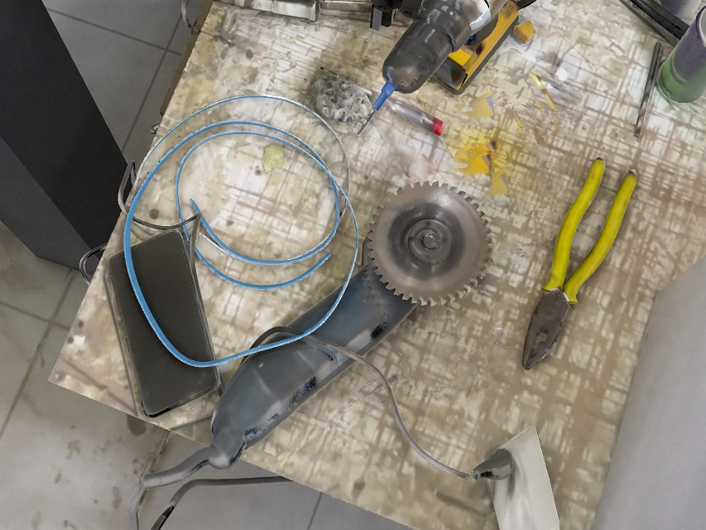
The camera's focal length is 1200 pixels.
Q: How far is pixel column 53, row 185 from me, looking through this camera (cm)?
A: 146.4 cm
Q: Can you tell how far the yellow handled pliers near column 554, row 300 is from the camera (cm)?
A: 112.3 cm
Q: Tell me the distance between the camera and pixel column 335, row 305. (in cm)
A: 105.2 cm
